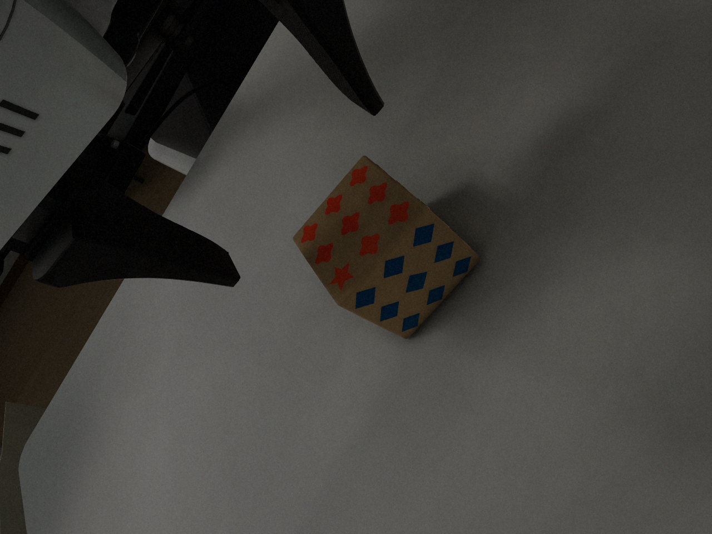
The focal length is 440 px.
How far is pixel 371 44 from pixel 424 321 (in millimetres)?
246

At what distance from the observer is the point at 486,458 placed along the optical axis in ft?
0.596

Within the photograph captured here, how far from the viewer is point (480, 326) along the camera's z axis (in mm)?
206

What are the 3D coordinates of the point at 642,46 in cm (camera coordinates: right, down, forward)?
(13.7, -10.5, 21.1)

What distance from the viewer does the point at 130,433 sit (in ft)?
1.150

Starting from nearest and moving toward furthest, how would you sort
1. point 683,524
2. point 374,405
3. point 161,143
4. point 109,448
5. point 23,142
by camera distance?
point 23,142 → point 683,524 → point 374,405 → point 109,448 → point 161,143

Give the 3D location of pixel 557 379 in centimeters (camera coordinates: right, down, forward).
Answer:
(8.1, 4.5, 17.7)

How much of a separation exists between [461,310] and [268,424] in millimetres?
136

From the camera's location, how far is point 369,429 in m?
0.221

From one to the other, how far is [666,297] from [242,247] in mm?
284

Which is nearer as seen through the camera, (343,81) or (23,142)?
(23,142)

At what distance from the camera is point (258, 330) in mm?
304

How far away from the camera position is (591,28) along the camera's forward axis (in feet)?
0.764

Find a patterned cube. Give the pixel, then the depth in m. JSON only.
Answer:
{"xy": [371, 223], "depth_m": 0.194}

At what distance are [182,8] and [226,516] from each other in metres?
0.255

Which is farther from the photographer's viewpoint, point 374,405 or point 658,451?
point 374,405

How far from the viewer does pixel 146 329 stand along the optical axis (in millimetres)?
402

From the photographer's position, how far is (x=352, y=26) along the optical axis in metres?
0.387
